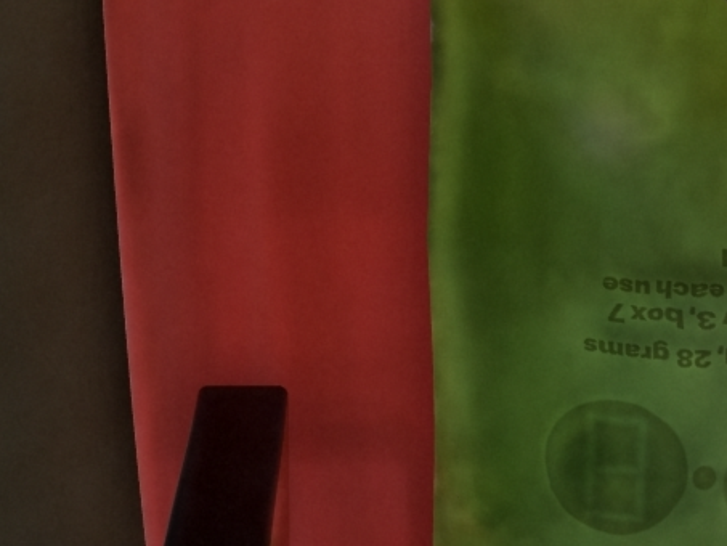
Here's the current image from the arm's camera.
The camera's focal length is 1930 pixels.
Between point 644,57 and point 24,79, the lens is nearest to point 644,57.
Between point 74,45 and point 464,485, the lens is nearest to point 464,485.
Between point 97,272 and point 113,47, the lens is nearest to point 113,47.
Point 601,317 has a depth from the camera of 5.6 inches.
